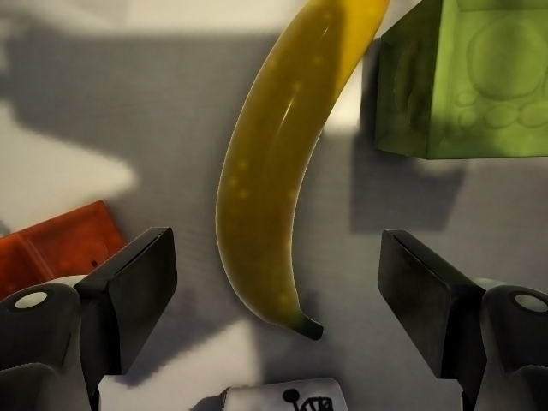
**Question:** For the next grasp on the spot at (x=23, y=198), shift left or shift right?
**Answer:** Left.

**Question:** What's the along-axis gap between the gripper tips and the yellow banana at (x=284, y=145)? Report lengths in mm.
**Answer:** About 23 millimeters.

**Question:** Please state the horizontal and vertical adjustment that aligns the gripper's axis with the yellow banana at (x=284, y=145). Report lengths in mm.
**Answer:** 3 millimeters right, then 33 millimeters up.

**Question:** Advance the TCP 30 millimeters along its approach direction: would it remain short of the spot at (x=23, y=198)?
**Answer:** Yes.

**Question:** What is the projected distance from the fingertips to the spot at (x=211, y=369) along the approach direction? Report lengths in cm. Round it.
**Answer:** About 6 centimeters.

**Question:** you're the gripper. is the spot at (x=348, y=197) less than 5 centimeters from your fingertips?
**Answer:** No.

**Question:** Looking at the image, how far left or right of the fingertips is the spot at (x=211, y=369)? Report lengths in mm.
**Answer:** 42 millimeters left.

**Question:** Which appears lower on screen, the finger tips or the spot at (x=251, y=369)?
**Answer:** The spot at (x=251, y=369).

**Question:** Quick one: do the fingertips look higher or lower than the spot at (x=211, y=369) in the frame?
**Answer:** Higher.

